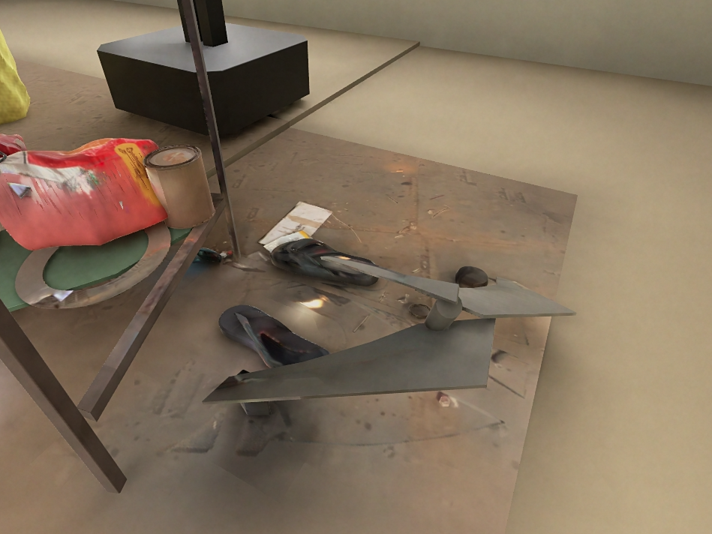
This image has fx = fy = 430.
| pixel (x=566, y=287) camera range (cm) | 103.7 |
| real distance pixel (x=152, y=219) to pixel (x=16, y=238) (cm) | 21.2 |
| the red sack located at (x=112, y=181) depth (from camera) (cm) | 77.2 |
